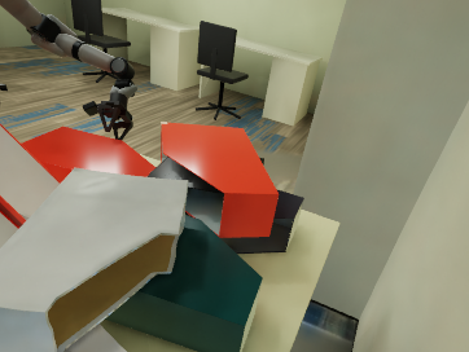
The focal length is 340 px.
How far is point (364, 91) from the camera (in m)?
1.253
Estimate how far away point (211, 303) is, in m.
0.595
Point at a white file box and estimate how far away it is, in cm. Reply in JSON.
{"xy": [66, 265], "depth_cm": 46.2}
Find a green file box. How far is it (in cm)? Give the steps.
Pixel: (210, 277)
Edges: (171, 342), (210, 229)
Span in pixels = √((210 − 171)² + (342 − 229)²) = 120 px
Physical span ≈ 24.4 cm
Distance = focal length × physical span ÷ span in pixels = 340 × 24.4 ÷ 120 = 69.1 cm
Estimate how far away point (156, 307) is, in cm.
60.3
